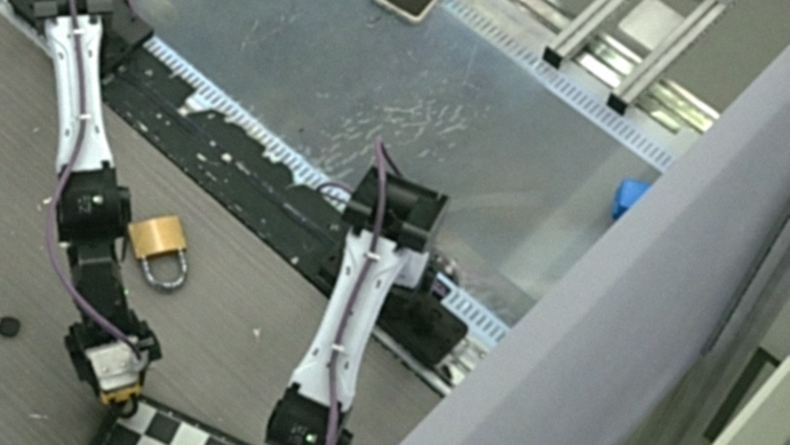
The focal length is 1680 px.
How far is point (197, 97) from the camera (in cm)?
234.5
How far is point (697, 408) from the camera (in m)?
2.216
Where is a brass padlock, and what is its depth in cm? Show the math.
Position in the image: (169, 241)
Endpoints: (137, 260), (186, 247)
Size in the image = sqrt((186 - 137)^2 + (260 - 247)^2) = 51 px
True size ≈ 6.5 cm
Depth = focal length * true size / size in the image = 1680 * 6.5 / 51 = 214.1 cm
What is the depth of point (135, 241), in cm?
218.6
